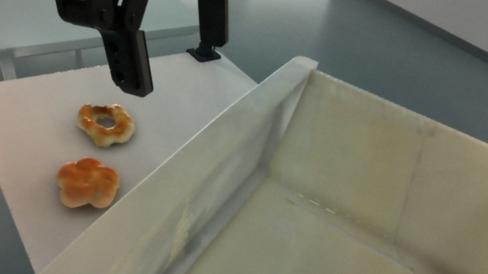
What's the minimum gripper opening that fits around the donut? Report lengths in cm. Tell me briefly. -> 9.9cm, roughly.
Who's closer to the camera, the donut or the bread roll? Answer in a sentence. -> The bread roll is closer.
